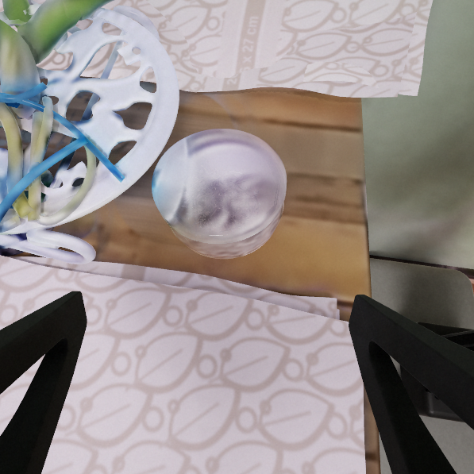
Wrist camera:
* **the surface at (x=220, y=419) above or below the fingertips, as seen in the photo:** below
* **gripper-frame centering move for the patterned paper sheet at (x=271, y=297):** right by 2 inches and down by 4 inches
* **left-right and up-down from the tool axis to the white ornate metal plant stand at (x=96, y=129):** left by 3 inches and up by 1 inch
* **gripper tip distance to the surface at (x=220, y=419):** 6 inches
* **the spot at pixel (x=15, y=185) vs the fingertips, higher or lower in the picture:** higher
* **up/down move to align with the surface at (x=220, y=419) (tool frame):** down by 5 inches
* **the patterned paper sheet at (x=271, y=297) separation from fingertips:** 6 inches
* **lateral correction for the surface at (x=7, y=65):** left
